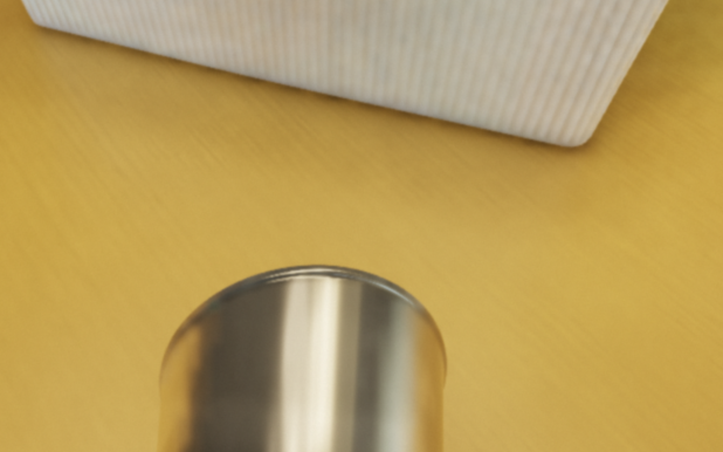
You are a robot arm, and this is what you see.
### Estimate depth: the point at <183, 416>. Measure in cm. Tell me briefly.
Around 13.7 centimeters.

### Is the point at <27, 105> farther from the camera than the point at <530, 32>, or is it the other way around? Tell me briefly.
The point at <27, 105>, I'd say.

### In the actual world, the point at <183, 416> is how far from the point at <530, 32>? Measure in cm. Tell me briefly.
Close to 24.8 centimeters.

